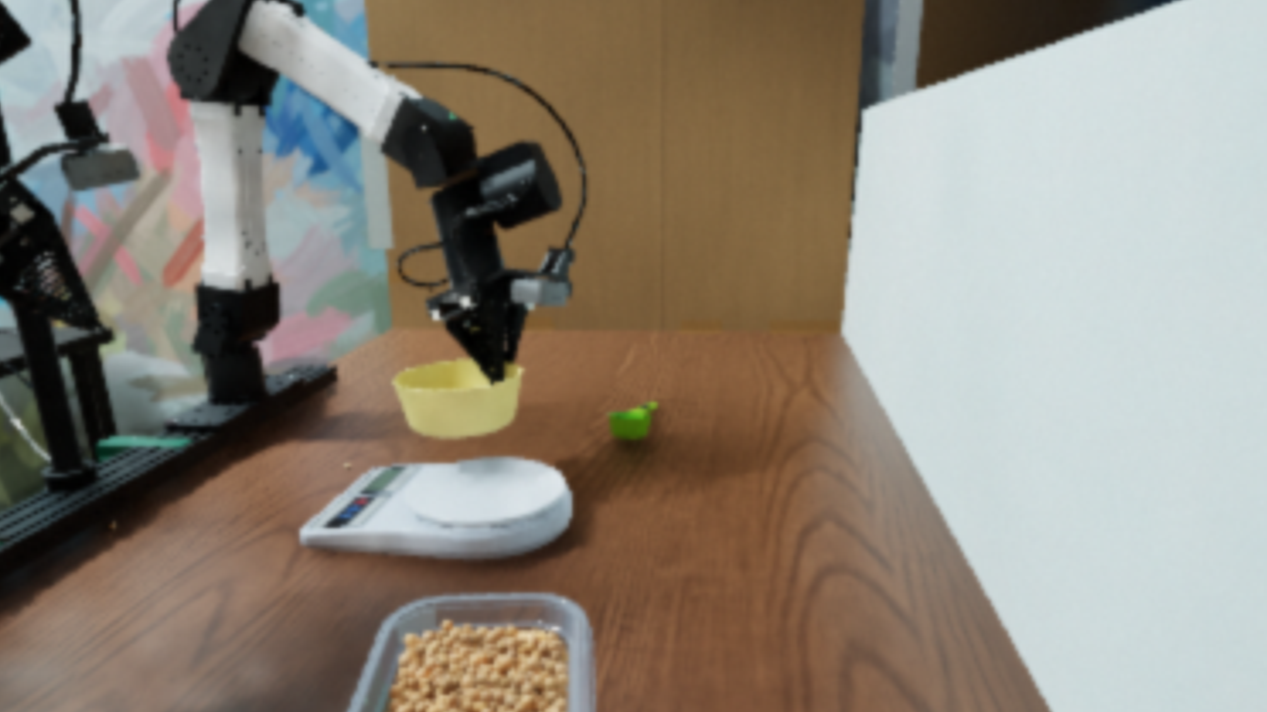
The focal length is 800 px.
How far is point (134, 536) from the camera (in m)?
0.708
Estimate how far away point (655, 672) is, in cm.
50.4
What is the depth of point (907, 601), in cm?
57.3
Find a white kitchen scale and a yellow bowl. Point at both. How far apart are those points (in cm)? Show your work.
White kitchen scale: pixel (468, 526), depth: about 63.6 cm
Yellow bowl: pixel (458, 403), depth: about 70.4 cm
Offset in the image plane: about 10.0 cm
Depth offset = 70.4 - 63.6 = 6.8 cm
Total distance = sqrt(offset in the image plane^2 + depth offset^2) = sqrt(10.0^2 + 6.8^2) = 12.1 cm
